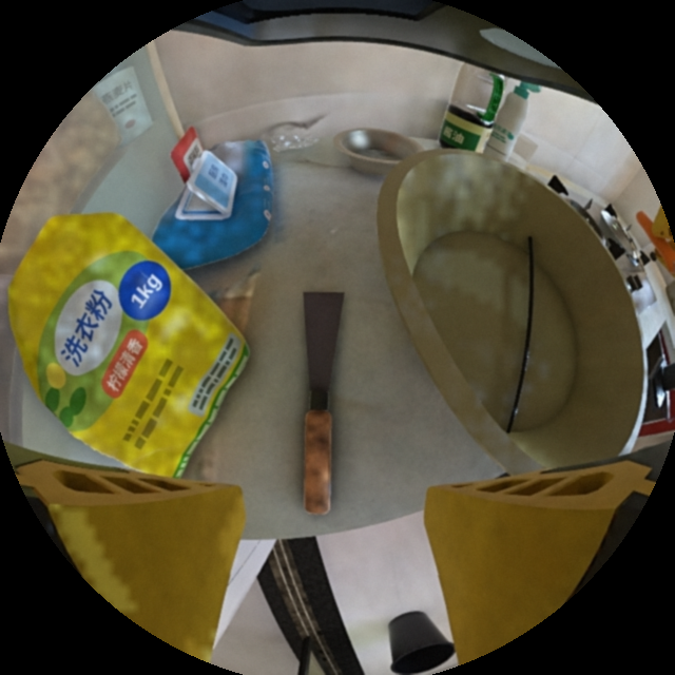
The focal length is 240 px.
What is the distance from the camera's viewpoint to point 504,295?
231 mm

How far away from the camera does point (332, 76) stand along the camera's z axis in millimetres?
239

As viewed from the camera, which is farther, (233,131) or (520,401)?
(233,131)

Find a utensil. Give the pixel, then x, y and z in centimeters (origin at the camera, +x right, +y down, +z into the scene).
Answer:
(328, 326), at (-0.8, -1.0, 21.3)

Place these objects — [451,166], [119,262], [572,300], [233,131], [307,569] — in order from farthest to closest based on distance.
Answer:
[307,569], [233,131], [572,300], [451,166], [119,262]

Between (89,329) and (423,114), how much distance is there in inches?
23.92

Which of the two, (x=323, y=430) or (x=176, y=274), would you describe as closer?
(x=176, y=274)

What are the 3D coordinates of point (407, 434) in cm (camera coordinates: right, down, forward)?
(5.9, 8.1, 18.5)

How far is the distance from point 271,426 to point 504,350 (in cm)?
23.6

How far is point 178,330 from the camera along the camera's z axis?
0.447ft

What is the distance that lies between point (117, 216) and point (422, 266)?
0.903ft

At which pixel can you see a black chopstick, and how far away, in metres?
(522, 377), 0.180 metres

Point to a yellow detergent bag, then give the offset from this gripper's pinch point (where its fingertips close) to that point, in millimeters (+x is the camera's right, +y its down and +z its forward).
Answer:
(109,327), offset (-141, -56, 42)

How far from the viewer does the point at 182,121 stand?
0.244m

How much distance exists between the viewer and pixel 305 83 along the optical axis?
0.247 m

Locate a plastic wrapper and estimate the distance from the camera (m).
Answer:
[293, 140], 0.323 m

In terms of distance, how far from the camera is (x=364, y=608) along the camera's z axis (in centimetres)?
56.5

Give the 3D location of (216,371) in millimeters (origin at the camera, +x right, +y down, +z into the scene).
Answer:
(-92, 26, 166)

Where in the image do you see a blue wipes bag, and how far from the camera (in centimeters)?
(242,212), 23.7 centimeters

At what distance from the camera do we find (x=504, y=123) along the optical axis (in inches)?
10.68

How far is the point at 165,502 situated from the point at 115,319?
0.460 ft

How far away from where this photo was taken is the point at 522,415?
7.22 inches
